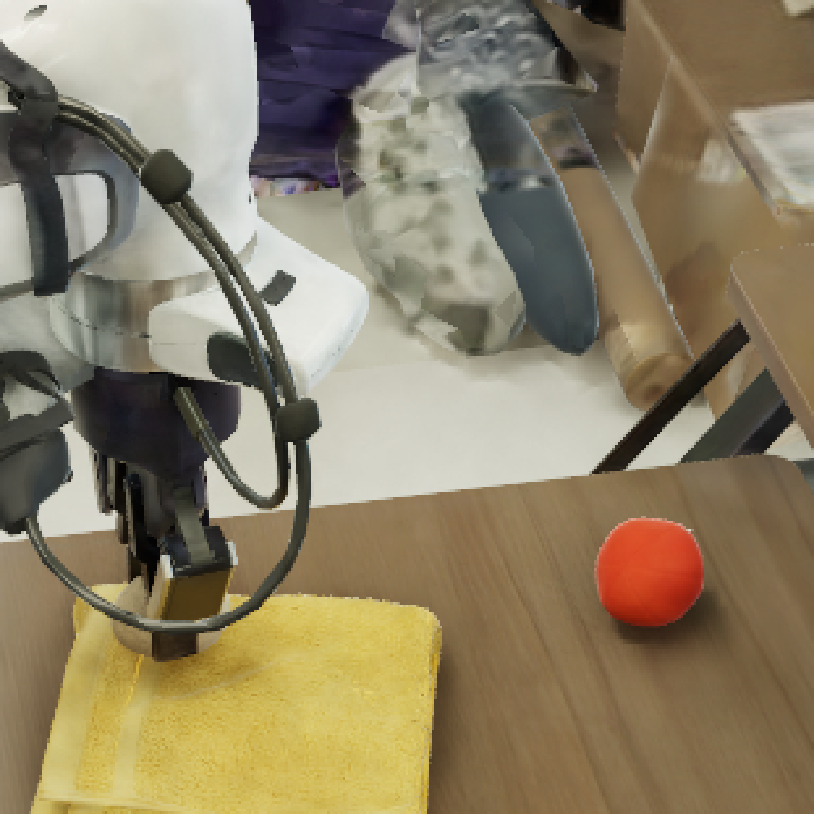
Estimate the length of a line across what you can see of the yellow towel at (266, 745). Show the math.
Physical span ≈ 17.0 cm
Endpoints: (52, 727), (428, 759)
Span in pixels = √((428 − 52)² + (759 − 727)²) = 377 px
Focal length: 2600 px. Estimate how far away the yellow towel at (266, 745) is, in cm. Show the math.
Distance = focal length × physical span ÷ span in pixels = 2600 × 17.0 ÷ 377 = 117.2 cm
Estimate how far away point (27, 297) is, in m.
1.102
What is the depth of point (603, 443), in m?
2.468
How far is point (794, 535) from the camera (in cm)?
130.0
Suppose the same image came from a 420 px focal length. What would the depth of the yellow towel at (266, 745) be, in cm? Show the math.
Distance = focal length × physical span ÷ span in pixels = 420 × 17.0 ÷ 377 = 18.9 cm
